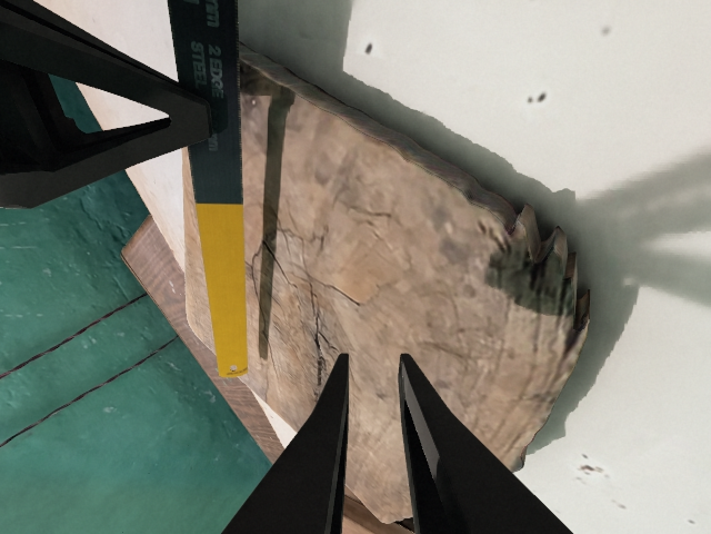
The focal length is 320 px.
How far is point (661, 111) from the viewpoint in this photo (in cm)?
10.5

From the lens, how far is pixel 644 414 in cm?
15.3

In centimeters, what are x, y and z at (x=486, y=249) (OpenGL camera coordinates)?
(5.3, 0.7, -13.0)

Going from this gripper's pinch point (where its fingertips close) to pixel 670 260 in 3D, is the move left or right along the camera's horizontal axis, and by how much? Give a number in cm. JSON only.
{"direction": "right", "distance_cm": 11.3}

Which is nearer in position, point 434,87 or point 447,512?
point 447,512

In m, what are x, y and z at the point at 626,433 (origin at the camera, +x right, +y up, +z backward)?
(0.139, -0.085, -0.163)

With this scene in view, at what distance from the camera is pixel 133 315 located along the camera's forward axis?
1.607 feet

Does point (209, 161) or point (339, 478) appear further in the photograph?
point (209, 161)

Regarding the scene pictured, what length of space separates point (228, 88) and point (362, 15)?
0.068 m

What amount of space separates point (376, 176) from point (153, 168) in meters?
0.258

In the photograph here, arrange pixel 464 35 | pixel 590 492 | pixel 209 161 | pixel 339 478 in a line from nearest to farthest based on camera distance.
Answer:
1. pixel 339 478
2. pixel 464 35
3. pixel 209 161
4. pixel 590 492

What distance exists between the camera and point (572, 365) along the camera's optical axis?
0.440ft

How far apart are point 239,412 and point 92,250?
0.326 meters

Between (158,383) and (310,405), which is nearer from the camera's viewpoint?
(310,405)

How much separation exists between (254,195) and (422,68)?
0.112 metres

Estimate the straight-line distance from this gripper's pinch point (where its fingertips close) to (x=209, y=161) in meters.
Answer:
0.118

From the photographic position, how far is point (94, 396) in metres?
0.449

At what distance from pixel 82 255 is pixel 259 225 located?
409mm

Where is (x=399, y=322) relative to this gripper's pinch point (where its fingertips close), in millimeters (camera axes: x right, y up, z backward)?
(17, 6, -57)

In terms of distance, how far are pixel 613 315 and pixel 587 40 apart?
0.359 feet

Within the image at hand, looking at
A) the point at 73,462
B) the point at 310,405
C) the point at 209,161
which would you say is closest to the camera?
the point at 209,161

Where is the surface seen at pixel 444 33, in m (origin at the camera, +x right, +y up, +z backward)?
(0.036, 0.093, -0.127)

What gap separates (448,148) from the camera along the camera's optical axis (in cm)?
14.7

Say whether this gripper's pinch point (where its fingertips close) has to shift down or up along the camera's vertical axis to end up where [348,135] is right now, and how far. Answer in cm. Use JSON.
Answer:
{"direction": "up", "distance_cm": 9.5}

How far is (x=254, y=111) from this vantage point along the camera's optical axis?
161 mm

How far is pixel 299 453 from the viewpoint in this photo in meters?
0.066

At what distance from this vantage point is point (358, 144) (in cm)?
14.2
